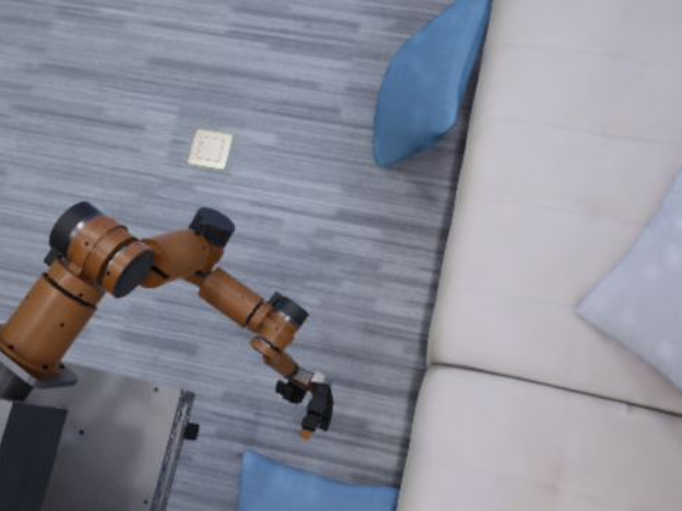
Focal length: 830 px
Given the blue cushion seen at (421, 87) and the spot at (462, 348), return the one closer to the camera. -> the spot at (462, 348)
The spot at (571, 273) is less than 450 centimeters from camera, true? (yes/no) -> yes
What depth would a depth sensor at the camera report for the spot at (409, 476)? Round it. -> approx. 191 centimeters
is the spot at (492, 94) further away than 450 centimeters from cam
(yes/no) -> no
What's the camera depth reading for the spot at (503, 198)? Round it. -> approx. 199 centimeters
